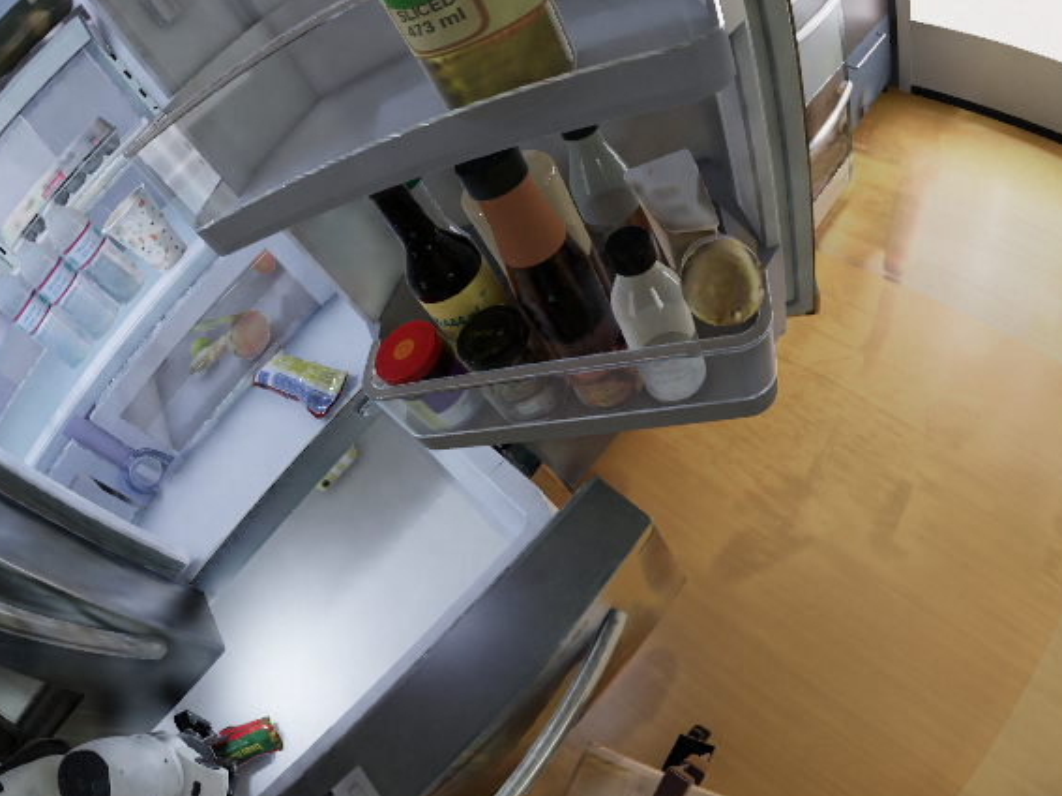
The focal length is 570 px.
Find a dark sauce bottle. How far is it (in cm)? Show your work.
Pixel: (545, 251)
Edge pixels: (506, 271), (573, 237)
Size in pixels = √((573 - 506)² + (271 - 237)²) = 75 px
Real size ≈ 4.8 cm
Distance from the camera = focal length × real size / size in pixels = 570 × 4.8 / 75 = 36.5 cm
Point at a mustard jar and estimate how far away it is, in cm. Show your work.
Pixel: (727, 272)
Edge pixels: (722, 234), (722, 325)
Size in pixels = 325 - 234 = 91 px
Real size ≈ 5.9 cm
Distance from the camera = focal length × real size / size in pixels = 570 × 5.9 / 91 = 37.0 cm
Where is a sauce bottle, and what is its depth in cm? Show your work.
Pixel: (463, 274)
Edge pixels: (406, 278), (467, 237)
Size in pixels = √((467 - 406)² + (278 - 237)²) = 73 px
Real size ≈ 5.8 cm
Distance from the camera = focal length × real size / size in pixels = 570 × 5.8 / 73 = 45.3 cm
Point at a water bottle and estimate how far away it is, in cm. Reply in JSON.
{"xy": [77, 231], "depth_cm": 57.6}
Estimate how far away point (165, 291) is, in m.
0.63
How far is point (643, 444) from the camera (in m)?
1.48
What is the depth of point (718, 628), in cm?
115.8
